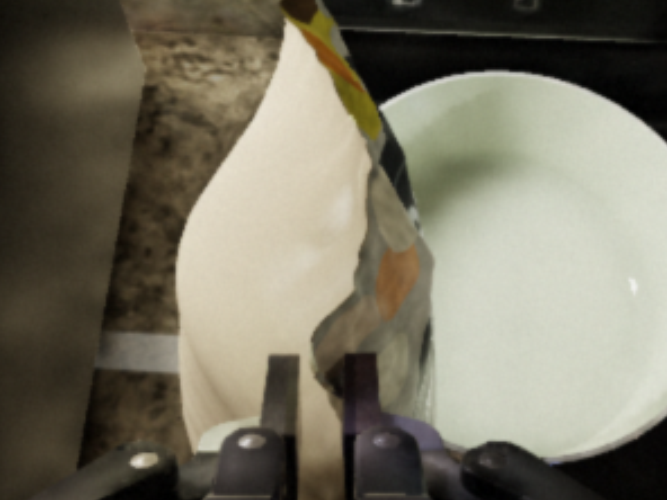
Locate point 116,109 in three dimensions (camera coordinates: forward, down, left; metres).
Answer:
(0.686, -0.110, 0.168)

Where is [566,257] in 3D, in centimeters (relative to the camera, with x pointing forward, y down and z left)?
(63.7, 0.5, -16.5)

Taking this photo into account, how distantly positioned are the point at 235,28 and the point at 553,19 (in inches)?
13.35

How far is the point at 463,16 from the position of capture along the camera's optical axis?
54.9cm

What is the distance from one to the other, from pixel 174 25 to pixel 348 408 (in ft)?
2.21

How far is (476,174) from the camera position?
660mm

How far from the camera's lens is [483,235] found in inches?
25.34

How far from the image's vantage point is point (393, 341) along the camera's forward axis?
22.9 cm

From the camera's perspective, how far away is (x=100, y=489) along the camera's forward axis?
15.2 cm

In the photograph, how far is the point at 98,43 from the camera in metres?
0.63

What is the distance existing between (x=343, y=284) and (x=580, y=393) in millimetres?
389

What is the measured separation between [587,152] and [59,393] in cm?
39.0

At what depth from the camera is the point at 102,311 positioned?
2.254ft

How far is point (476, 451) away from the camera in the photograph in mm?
163

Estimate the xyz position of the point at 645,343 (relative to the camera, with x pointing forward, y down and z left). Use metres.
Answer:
(0.607, 0.062, -0.209)

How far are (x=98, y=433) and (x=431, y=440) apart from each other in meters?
0.54

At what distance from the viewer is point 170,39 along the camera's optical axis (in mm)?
800
